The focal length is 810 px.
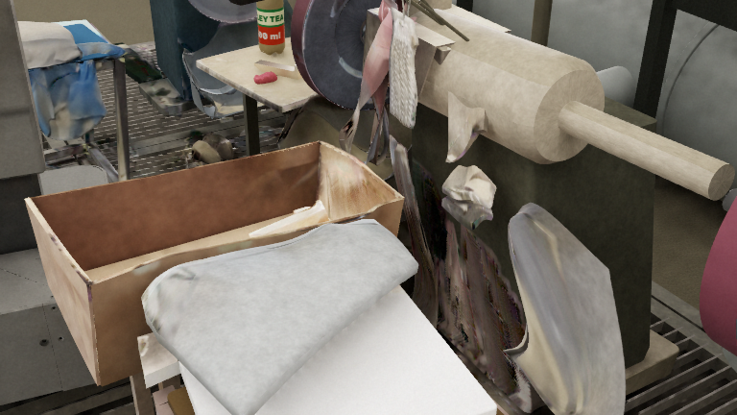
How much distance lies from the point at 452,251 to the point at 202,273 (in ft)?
2.189

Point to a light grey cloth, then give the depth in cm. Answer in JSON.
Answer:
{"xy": [206, 321], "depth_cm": 84.7}

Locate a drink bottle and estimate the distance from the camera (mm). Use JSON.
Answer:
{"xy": [274, 10], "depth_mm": 1951}

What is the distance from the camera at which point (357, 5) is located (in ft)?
5.111

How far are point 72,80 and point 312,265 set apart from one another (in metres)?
1.237

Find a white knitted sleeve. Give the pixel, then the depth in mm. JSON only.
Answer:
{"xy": [405, 57], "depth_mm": 1281}

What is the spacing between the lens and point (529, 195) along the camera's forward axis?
4.138ft

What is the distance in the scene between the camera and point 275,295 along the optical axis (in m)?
0.880

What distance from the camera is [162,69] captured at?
9.411ft

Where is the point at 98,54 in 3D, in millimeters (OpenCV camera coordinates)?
(-650, -369, 1953)

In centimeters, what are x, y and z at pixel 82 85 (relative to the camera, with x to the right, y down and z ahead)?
(-68.7, -29.3, 194.4)

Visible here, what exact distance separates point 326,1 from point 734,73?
98.9 cm

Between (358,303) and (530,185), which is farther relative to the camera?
(530,185)

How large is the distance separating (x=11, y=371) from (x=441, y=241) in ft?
2.554

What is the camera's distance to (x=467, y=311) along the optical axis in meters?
1.485

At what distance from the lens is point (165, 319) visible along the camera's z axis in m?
0.864

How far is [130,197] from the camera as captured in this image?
1.200 meters

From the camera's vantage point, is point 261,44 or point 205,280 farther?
point 261,44

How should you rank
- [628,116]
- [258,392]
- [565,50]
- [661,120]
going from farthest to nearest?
[565,50] → [661,120] → [628,116] → [258,392]

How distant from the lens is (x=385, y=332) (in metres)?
0.951
